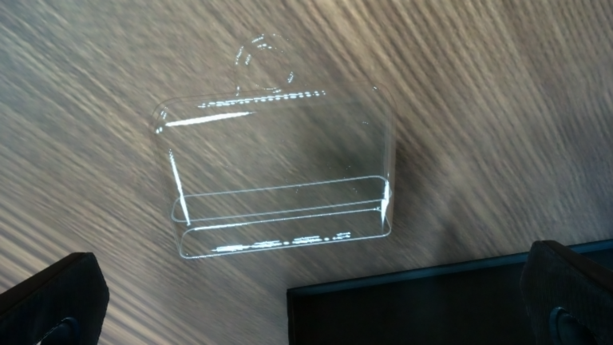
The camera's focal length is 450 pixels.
the surface at (476, 20) vs the surface at (438, 132) closest = surface at (476, 20)
lens-to-surface at (59, 116) distance (millimetres) = 142
real distance the surface at (409, 25) to the surface at (59, 116) (millimetres) = 112
the surface at (569, 178) depth (millimetres) = 179
